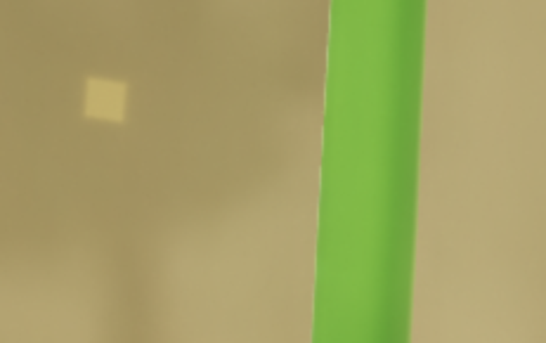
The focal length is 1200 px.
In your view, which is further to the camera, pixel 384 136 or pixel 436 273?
pixel 436 273

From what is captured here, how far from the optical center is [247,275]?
146 millimetres

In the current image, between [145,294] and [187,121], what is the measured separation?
23mm

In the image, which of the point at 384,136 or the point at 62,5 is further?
the point at 62,5

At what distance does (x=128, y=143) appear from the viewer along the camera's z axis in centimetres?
14.5

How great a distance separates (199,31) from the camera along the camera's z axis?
0.460 feet

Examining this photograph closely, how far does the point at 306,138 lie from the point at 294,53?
0.033 feet

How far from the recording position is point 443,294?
0.462 feet

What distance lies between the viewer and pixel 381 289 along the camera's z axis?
0.075m

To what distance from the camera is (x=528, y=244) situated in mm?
137

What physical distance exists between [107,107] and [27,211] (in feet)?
0.057

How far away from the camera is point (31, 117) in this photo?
14.7 centimetres

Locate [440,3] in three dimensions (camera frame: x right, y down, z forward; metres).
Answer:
(0.019, -0.019, 0.133)

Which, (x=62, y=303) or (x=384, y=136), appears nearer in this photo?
(x=384, y=136)

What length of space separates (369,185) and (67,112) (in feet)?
0.262

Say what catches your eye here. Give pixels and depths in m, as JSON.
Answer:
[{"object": "green bottle brush", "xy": [372, 322], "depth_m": 0.076}]

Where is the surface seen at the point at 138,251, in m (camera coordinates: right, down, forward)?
(-0.017, 0.010, 0.148)

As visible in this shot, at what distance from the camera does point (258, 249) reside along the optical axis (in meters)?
0.145
